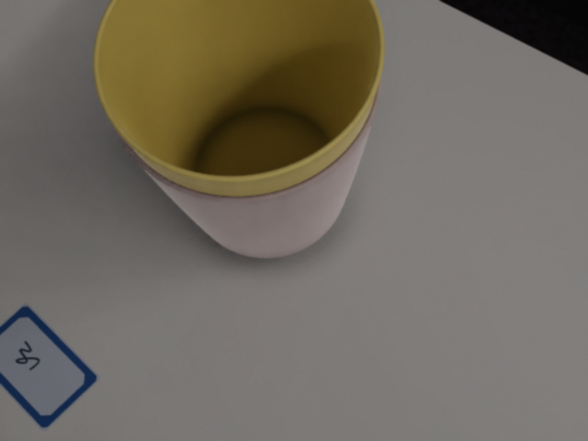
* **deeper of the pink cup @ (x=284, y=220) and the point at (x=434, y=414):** point at (x=434, y=414)
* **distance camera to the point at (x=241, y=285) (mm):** 283
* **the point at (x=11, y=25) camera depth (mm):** 326
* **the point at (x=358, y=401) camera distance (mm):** 267
